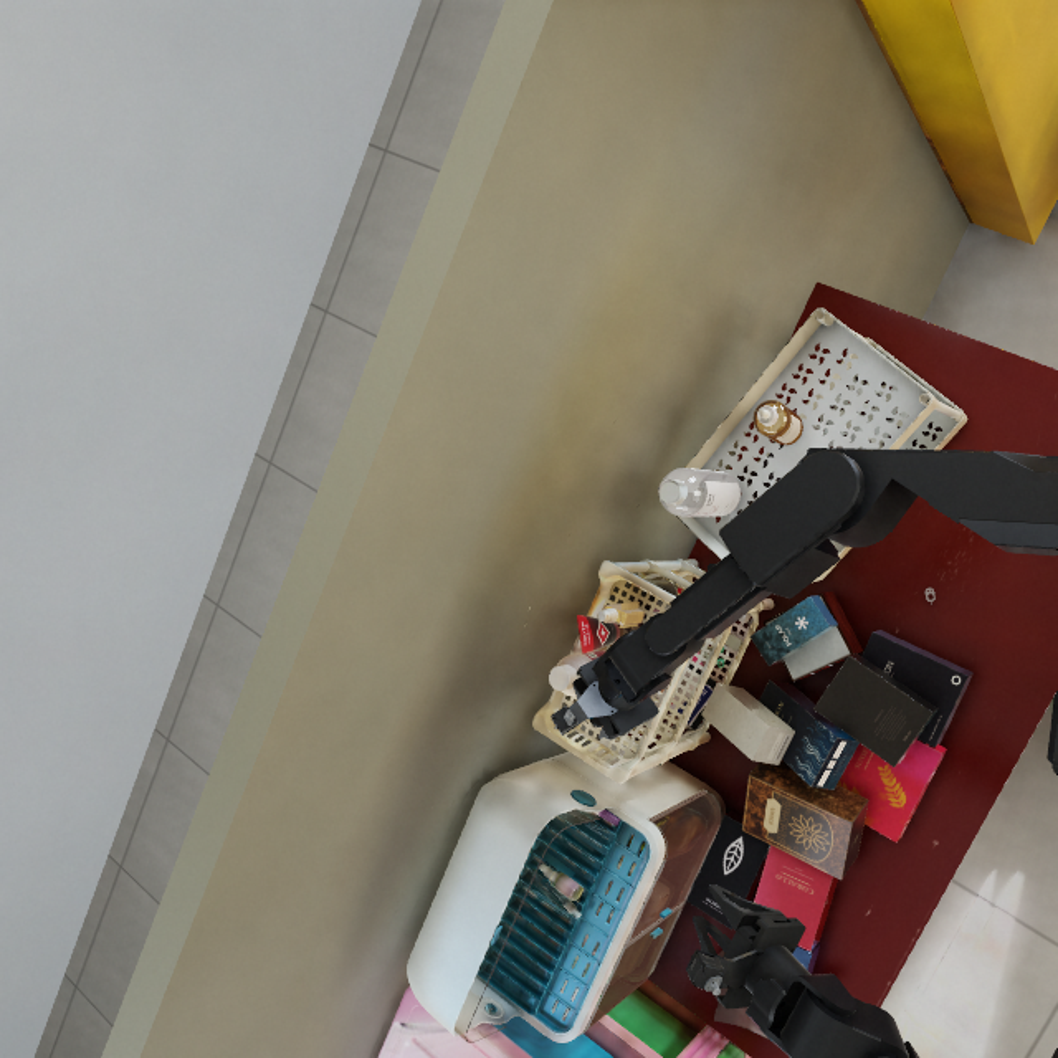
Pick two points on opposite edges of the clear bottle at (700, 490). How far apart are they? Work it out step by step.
Physical span ≈ 6.0 cm
Edge pixels: (700, 469), (700, 515)
Apparent span = 515 - 469 = 46 px
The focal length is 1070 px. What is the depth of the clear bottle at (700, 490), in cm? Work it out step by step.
Distance = focal length * physical span / apparent span = 1070 * 6.0 / 46 = 139.6 cm
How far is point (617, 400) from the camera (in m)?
1.384
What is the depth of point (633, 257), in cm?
125.4
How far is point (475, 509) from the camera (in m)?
1.224
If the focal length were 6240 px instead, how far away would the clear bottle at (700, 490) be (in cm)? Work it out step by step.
Distance = focal length * physical span / apparent span = 6240 * 6.0 / 46 = 813.9 cm
